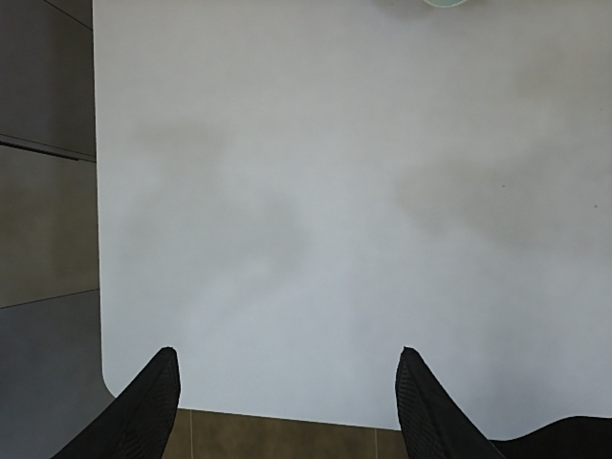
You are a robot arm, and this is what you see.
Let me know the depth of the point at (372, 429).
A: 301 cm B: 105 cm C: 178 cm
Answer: B
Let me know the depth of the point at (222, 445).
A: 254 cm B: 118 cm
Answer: B
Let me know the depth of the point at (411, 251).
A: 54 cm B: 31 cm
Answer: B
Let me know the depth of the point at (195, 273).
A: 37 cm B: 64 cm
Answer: A
